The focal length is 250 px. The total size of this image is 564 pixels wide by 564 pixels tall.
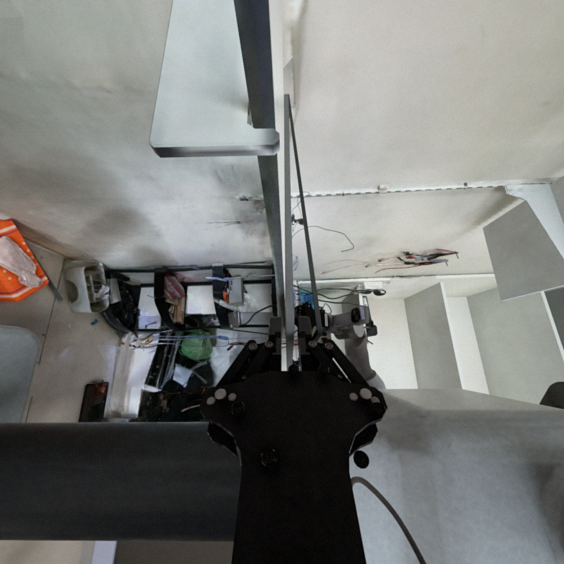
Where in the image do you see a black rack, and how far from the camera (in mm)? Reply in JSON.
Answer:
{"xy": [166, 316], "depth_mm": 1159}

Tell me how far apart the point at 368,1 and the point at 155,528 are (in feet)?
2.209

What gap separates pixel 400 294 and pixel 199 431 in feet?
5.574

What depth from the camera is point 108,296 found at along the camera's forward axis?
1099 mm

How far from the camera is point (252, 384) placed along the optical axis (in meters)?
0.129

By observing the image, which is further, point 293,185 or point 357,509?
point 293,185

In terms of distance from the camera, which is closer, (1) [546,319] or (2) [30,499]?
(2) [30,499]

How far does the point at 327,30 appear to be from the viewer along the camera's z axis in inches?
12.81

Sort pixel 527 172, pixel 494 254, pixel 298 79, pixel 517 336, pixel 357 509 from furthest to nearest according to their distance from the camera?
pixel 517 336
pixel 494 254
pixel 527 172
pixel 298 79
pixel 357 509

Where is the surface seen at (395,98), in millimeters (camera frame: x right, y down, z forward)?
(191, -307, 416)

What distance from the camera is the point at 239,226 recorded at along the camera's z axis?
2.647ft

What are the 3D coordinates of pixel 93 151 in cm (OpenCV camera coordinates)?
(-38.1, -26.4, 50.1)

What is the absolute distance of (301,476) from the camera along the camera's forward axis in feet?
0.313

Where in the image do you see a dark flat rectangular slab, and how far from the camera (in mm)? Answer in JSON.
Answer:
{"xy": [94, 413], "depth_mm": 1067}

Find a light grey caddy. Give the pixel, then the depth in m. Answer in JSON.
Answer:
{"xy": [87, 301], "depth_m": 0.989}

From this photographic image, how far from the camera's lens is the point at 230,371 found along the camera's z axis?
5.51 inches

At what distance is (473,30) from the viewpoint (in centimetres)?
33.0

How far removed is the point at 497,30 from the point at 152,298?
4.908ft

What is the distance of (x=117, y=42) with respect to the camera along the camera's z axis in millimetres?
331

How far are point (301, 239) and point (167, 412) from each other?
1.296 meters
